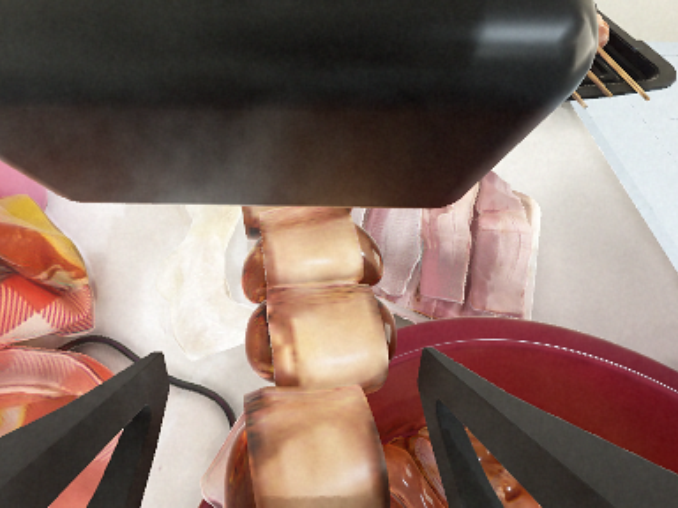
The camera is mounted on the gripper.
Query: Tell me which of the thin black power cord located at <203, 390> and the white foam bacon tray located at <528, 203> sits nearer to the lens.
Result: The thin black power cord
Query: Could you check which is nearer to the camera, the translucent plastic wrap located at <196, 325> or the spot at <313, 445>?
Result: The spot at <313, 445>
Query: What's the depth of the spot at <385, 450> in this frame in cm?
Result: Around 23.3 cm
